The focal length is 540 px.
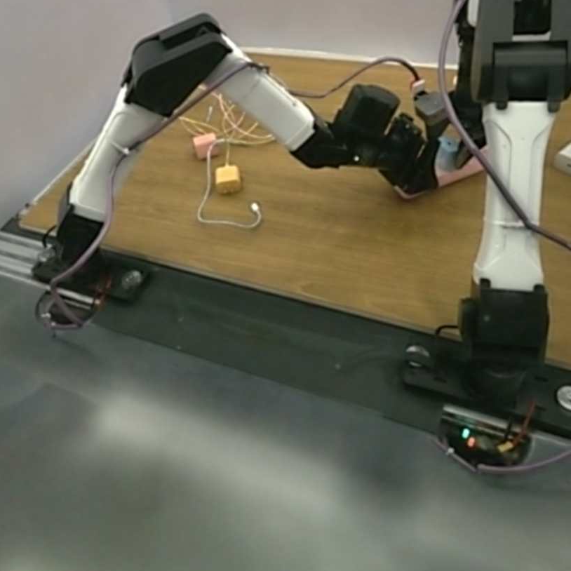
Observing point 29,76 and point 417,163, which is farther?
point 29,76

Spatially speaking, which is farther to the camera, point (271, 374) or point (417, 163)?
point (417, 163)

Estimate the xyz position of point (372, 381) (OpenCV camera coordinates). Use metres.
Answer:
(0.110, 0.120, 0.717)

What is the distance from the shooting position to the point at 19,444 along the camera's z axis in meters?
0.705

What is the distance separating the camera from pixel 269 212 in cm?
93.8

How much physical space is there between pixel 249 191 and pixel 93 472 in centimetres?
53.1

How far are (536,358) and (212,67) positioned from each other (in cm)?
49.3

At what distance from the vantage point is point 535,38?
3.596 feet

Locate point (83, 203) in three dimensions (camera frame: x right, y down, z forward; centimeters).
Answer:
(-28.4, -11.6, 73.0)

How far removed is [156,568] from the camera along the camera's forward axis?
604 millimetres

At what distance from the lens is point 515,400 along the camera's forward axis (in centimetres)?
66.3

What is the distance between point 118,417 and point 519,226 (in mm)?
536

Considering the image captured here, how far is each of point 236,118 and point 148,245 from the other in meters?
0.393

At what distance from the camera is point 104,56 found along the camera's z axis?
45.83 inches

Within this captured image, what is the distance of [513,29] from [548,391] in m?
0.417

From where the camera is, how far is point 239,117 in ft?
3.736

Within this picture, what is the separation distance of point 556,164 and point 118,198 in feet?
2.592

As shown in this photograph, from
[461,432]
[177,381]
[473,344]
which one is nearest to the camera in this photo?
[473,344]

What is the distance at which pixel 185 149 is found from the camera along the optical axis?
1081 millimetres

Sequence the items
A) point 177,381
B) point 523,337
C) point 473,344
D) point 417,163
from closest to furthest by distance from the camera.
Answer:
point 523,337, point 473,344, point 177,381, point 417,163

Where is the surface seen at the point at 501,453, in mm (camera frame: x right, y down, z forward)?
(251, 193, 674)

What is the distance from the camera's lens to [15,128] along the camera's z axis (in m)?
0.994

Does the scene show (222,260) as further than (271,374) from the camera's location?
Yes
